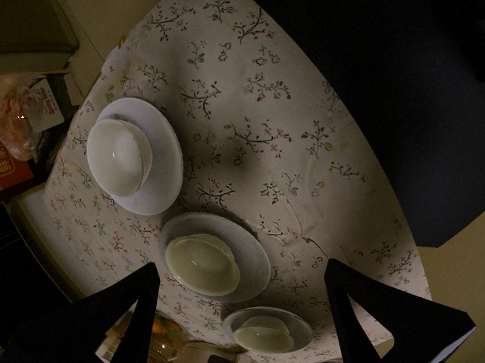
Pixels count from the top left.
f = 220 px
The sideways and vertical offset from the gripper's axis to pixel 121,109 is 15.9 cm to the left and 7.8 cm up.
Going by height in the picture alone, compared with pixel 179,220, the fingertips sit lower.
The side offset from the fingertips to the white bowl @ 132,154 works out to 15.0 cm to the left.
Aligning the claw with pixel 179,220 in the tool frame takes 8.1 cm to the left and 7.3 cm down.
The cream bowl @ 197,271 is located 25.2 cm from the end effector's fingertips.
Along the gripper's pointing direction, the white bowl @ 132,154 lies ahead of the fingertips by 20.4 cm.
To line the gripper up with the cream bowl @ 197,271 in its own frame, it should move 6.7 cm to the left and 17.0 cm down.
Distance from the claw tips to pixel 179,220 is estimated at 20.2 cm.
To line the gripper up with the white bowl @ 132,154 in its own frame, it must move 1.2 cm up.
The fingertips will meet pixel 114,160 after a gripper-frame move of 18.6 cm to the left, 0.3 cm up and 20.8 cm forward.
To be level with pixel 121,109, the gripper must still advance 20.0 cm.
